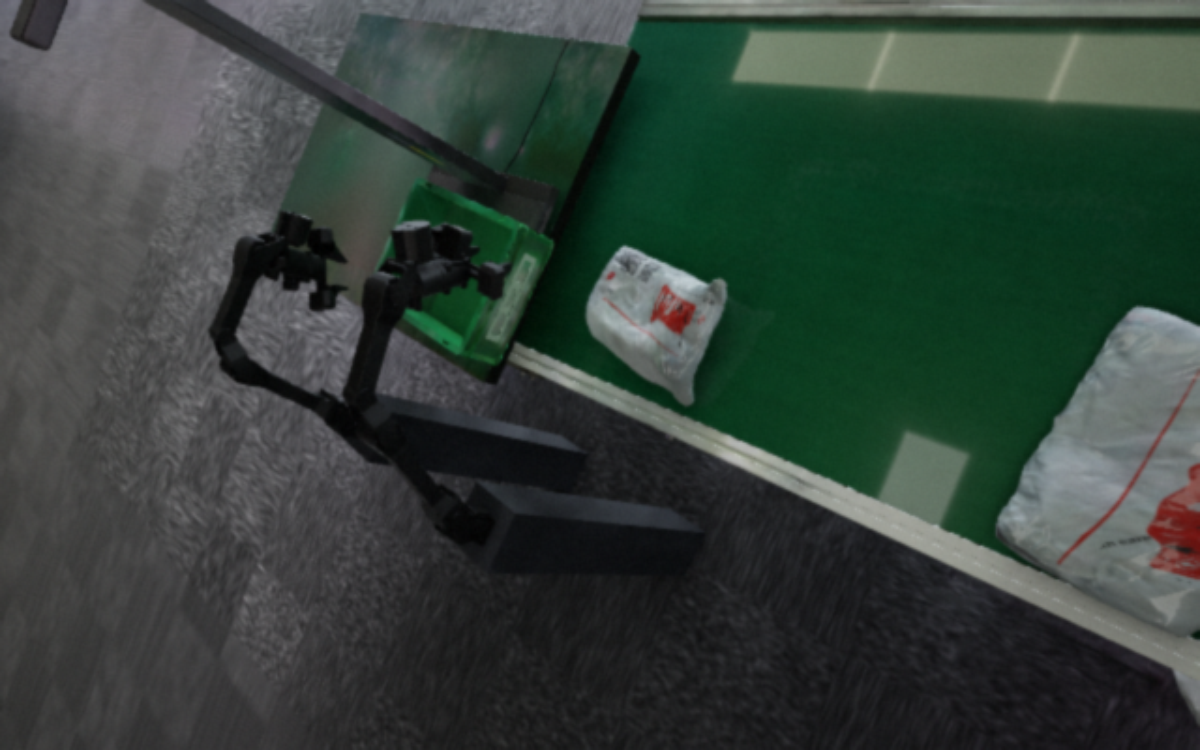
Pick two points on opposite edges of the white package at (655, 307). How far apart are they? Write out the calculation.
Physical span ≈ 21.8 cm
Opposite edges: (633, 371), (670, 266)
Apparent span = √((670 - 633)² + (371 - 266)²) = 111 px
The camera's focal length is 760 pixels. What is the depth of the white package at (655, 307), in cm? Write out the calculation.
Depth = focal length · physical span / apparent span = 760 · 21.8 / 111 = 149.3 cm
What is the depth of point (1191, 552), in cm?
93.7
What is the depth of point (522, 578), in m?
2.55
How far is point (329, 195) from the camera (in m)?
2.27
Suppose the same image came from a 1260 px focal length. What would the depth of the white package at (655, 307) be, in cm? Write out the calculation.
Depth = focal length · physical span / apparent span = 1260 · 21.8 / 111 = 247.5 cm
